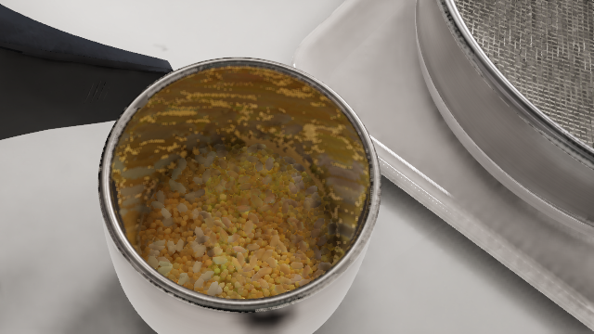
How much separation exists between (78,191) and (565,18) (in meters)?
0.234

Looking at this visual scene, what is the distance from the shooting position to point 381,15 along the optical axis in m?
0.255

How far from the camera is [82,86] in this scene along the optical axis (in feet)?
0.522

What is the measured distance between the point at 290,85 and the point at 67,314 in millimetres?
110

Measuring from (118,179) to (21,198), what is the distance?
3.37 inches

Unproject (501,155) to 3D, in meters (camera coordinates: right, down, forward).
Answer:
(0.077, -0.004, 0.203)

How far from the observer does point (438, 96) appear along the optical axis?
0.728 feet

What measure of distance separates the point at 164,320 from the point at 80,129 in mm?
111

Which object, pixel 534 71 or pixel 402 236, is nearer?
pixel 402 236

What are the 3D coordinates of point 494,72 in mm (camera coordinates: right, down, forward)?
(66, -32, 182)

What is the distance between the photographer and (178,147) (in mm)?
168

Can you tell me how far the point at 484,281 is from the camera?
20.5 centimetres

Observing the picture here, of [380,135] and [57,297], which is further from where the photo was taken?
[380,135]

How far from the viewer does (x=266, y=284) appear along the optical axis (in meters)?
0.161

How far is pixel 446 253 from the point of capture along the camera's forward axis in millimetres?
209

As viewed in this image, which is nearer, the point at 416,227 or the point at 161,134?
the point at 161,134

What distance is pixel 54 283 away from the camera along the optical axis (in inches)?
7.32
